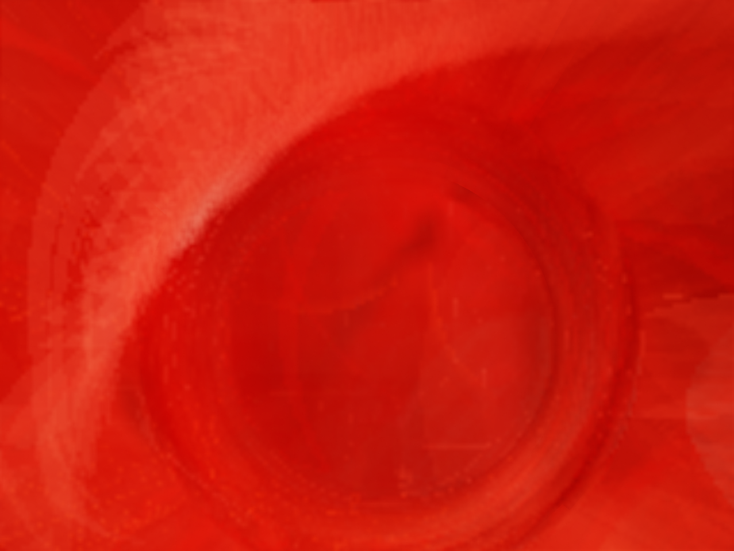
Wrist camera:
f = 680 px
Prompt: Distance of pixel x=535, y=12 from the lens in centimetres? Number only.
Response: 7.5

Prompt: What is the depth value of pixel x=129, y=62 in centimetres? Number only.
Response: 6.9

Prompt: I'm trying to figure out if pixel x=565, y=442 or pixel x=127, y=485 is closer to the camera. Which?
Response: pixel x=127, y=485

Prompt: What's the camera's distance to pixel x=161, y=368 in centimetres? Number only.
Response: 9.5

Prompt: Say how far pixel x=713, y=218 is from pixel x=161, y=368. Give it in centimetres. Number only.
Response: 7.3

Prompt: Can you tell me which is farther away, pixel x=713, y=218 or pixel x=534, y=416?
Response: pixel x=534, y=416

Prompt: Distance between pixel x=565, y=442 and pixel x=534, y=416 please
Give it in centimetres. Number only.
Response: 0.6

